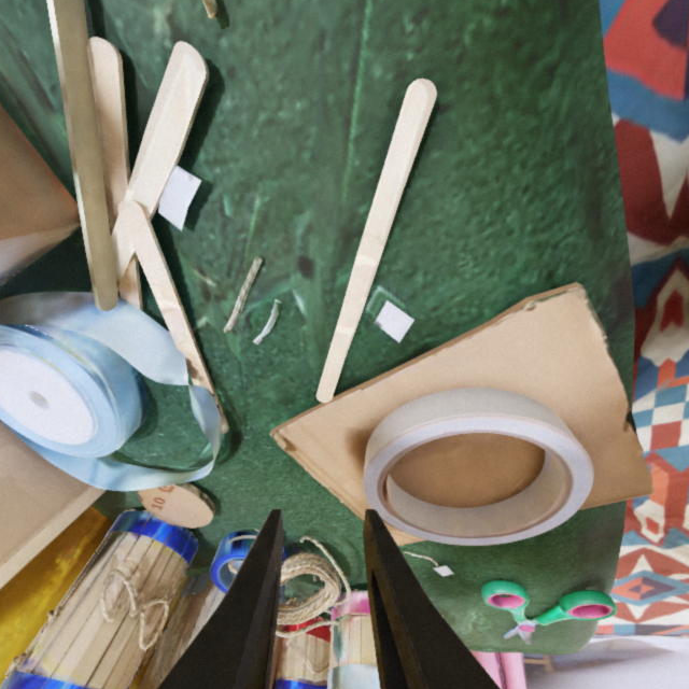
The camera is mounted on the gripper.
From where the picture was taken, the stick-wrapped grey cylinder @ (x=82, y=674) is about 140 mm away.
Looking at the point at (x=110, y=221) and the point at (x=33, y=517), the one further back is the point at (x=33, y=517).
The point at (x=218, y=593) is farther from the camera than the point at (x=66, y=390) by 109 mm.
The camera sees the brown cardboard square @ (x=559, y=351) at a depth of 120 mm.
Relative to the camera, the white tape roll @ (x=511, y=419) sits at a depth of 116 mm.
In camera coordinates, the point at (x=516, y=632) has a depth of 256 mm.
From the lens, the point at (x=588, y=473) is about 125 mm away.
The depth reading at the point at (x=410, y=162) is 96 mm.
